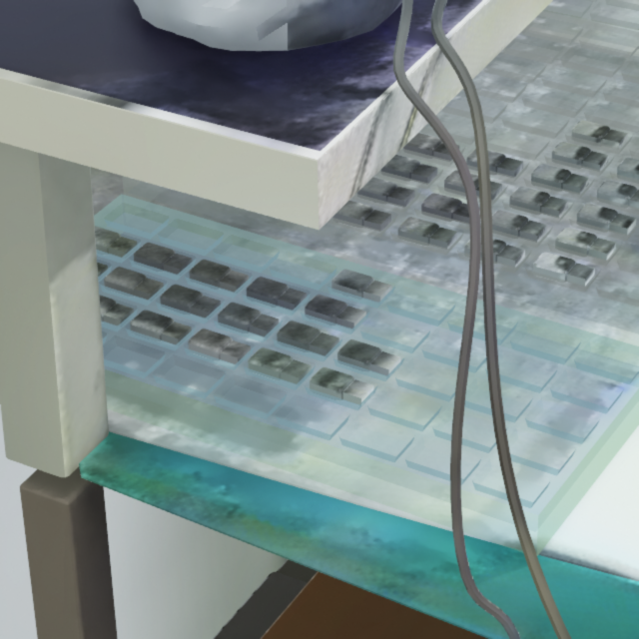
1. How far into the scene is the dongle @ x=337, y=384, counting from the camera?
42.3 in
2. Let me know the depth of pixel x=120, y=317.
44.4 in
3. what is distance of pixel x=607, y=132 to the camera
49.3 in
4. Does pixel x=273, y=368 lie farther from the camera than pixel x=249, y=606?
No
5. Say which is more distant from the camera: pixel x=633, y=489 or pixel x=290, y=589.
Pixel x=290, y=589
